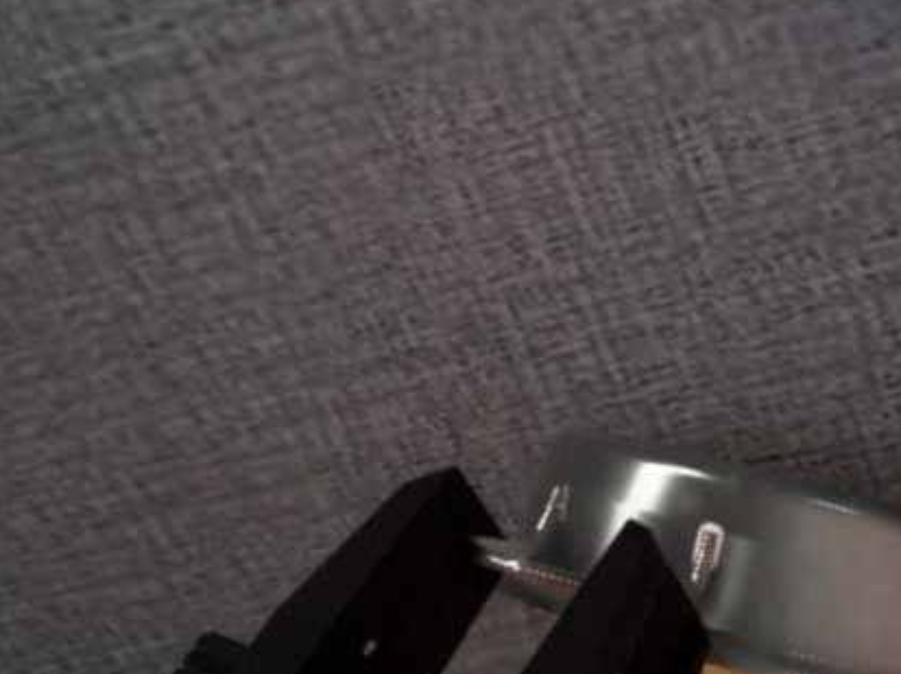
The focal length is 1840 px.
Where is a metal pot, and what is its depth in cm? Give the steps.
Pixel: (745, 535)
Endpoints: (725, 669), (776, 473)
Size in pixels = √((776 − 725)² + (669 − 473)²) = 203 px
True size ≈ 3.3 cm
Depth = focal length × true size / size in pixels = 1840 × 3.3 / 203 = 29.9 cm
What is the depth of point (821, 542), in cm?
30.3
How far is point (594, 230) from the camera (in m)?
0.376
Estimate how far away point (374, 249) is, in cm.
37.8
